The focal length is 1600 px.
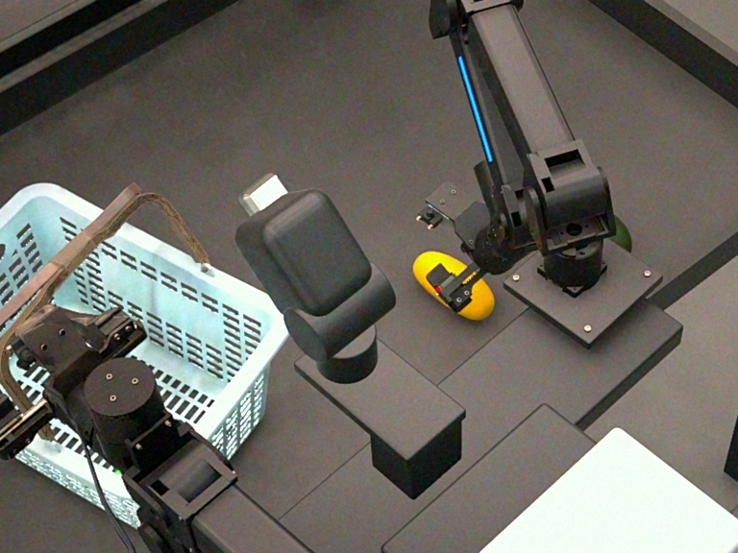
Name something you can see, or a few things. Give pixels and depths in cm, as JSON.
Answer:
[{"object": "light blue basket", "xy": [24, 204], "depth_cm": 194.4}]

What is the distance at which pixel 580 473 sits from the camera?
1372 mm

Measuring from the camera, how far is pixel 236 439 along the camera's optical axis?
6.272 ft

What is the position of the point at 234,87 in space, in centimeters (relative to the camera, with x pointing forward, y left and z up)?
(232.8, 19.5, 27.4)

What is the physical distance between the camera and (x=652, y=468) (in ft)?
4.501

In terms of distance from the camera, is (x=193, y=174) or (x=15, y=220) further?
(x=193, y=174)

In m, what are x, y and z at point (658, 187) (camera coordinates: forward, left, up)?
(2.177, -0.395, 0.121)

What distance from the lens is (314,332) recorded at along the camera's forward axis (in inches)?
57.43

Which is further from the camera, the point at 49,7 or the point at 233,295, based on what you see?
the point at 49,7

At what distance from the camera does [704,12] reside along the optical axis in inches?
139.09

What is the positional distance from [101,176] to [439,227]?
48.1 centimetres

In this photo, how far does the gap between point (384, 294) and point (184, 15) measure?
1.023 m

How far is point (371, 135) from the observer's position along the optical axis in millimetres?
2258

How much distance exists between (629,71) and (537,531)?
112.6 centimetres

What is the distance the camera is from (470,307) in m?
2.015

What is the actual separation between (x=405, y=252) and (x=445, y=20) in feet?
1.533

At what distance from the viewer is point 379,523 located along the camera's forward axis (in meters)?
1.544

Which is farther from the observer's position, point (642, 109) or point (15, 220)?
point (642, 109)
